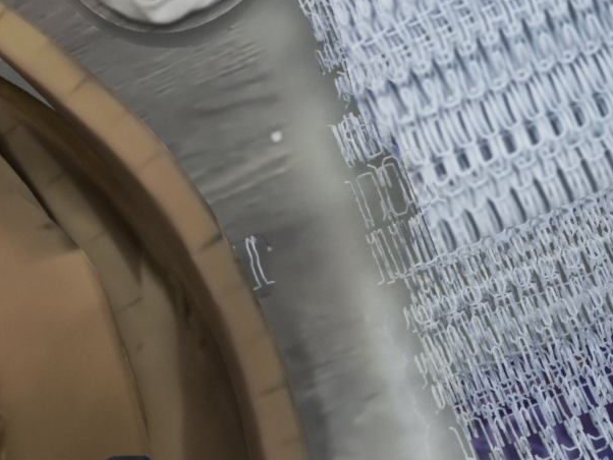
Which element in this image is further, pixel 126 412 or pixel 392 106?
pixel 392 106

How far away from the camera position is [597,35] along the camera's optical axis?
14.90 inches

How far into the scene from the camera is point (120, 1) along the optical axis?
0.467 metres

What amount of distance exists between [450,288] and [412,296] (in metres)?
0.023

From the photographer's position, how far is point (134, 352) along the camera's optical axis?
366mm

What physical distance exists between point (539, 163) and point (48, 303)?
180mm

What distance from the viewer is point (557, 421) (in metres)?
0.342

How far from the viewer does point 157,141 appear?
0.353 metres

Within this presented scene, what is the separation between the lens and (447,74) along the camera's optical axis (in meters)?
0.388

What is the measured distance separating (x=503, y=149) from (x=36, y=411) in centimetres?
18.9

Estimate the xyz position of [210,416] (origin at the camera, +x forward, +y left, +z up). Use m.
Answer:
(0.348, 0.031, -0.060)

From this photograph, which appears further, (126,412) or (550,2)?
(550,2)

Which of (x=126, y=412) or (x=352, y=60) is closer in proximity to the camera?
(x=126, y=412)

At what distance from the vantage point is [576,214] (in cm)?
37.4

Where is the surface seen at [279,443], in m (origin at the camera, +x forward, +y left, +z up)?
(0.333, 0.008, -0.065)

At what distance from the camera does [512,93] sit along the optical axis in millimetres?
382

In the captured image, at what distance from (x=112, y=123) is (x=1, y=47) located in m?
0.043

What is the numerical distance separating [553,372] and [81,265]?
0.154m

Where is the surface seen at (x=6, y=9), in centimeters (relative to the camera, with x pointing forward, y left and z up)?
(35.7, 9.6, 7.1)

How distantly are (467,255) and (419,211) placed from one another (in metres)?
0.026

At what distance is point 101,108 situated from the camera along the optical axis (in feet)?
1.161
